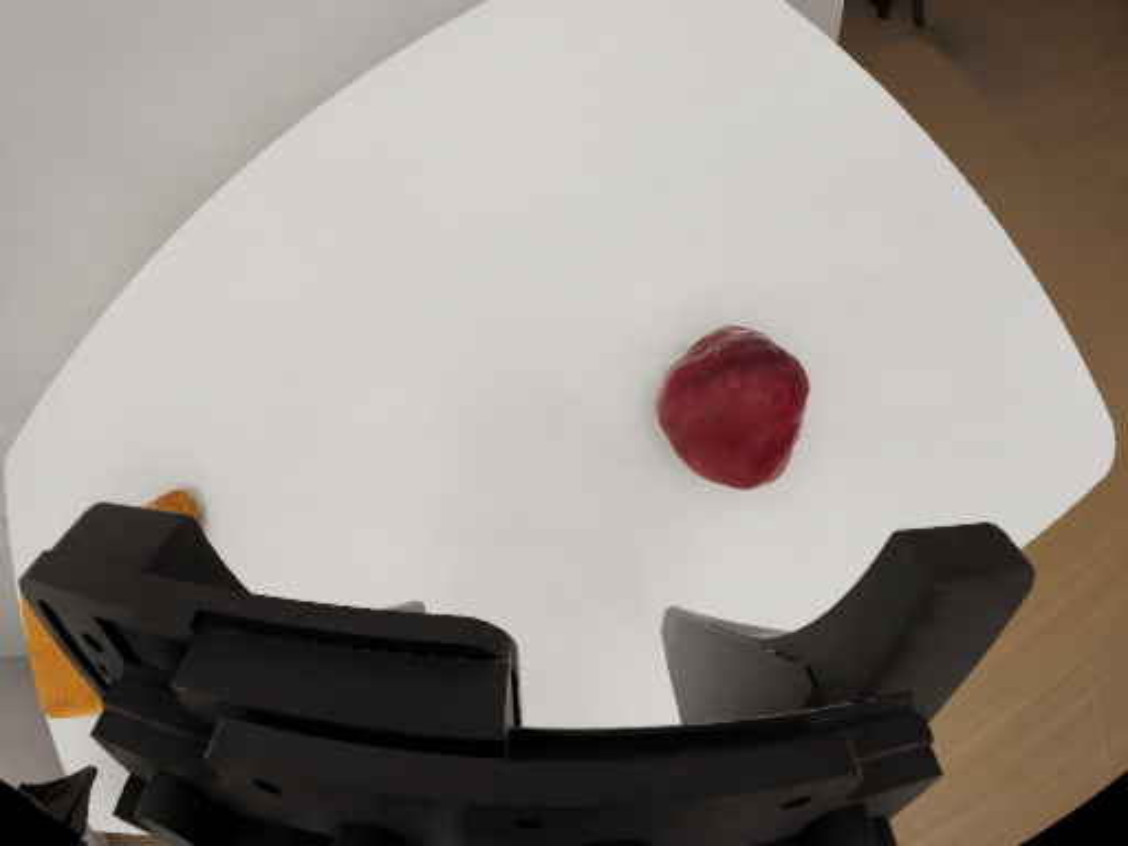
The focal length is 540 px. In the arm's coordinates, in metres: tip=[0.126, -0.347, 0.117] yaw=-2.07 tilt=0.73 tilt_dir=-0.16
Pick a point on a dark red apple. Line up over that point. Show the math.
Dark red apple: at (739, 428)
Spot straight below the gripper: (617, 572)
Error right in the image ≈ 0.063 m
Error up in the image ≈ 0.070 m
Image right, in the arm's axes = (cos(yaw), sin(yaw)) = (cos(-2.07), sin(-2.07)) = (-0.479, -0.878)
Image up, in the arm's axes = (-sin(yaw), cos(yaw)) = (0.878, -0.479)
Move = error right × image right + error up × image up = 0.063 × (-0.479, -0.878) + 0.070 × (0.878, -0.479) = (0.031, -0.089) m
Target = tip + move = (0.126, -0.347) + (0.031, -0.089) = (0.157, -0.436) m
Length of the move = √(0.031² + (-0.089)²) = 0.094 m
Lined up to begin with (within 0.02 m)? 0.094 ≥ 0.02, so no
